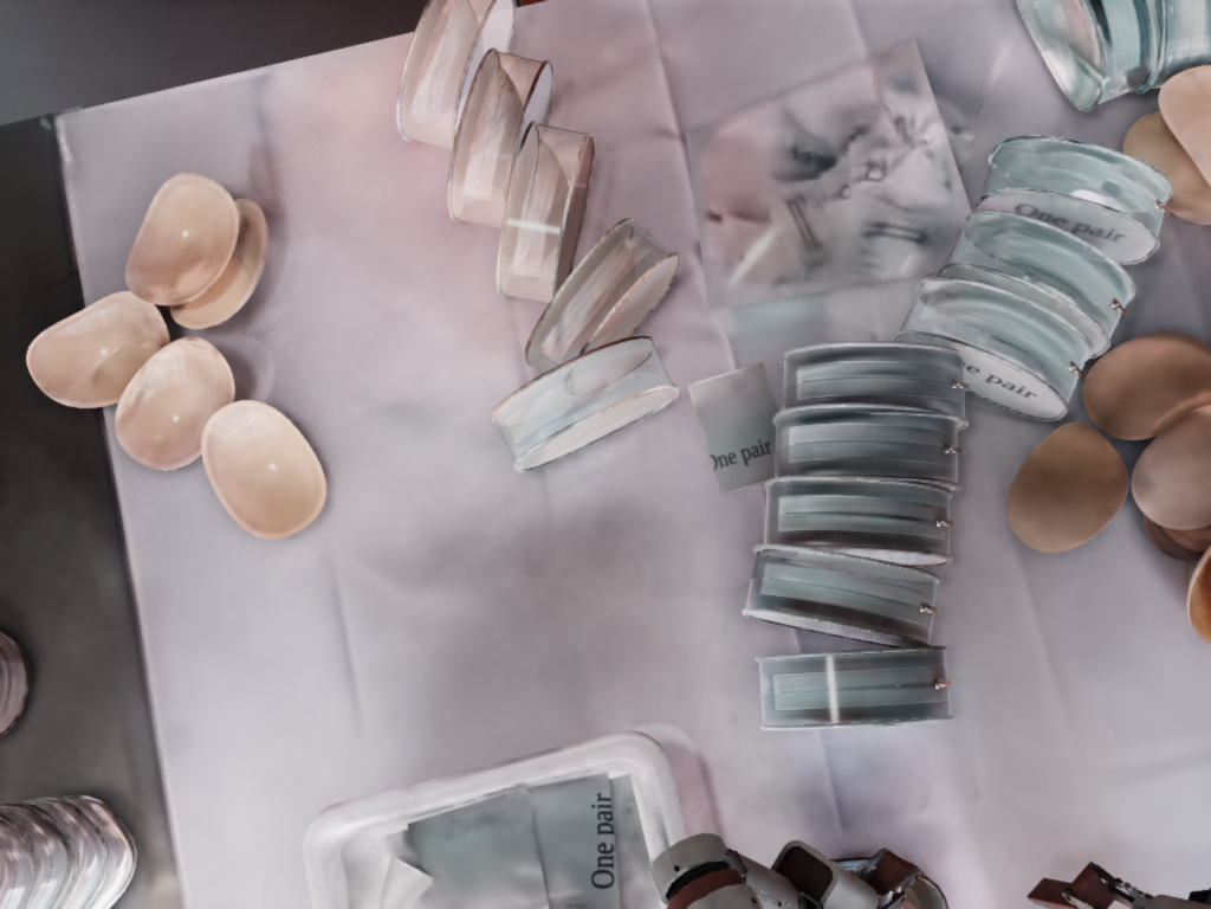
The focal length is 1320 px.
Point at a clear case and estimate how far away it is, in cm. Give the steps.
Location: (820, 702)
Opposite edges: (761, 693), (952, 683)
Span in the image = √((952 − 761)² + (693 − 683)²) = 191 px
True span ≈ 15.8 cm
Distance from the camera = focal length × true span / span in the image = 1320 × 15.8 / 191 = 109.2 cm
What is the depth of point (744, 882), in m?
0.731
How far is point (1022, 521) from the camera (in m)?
1.168
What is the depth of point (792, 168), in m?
1.238
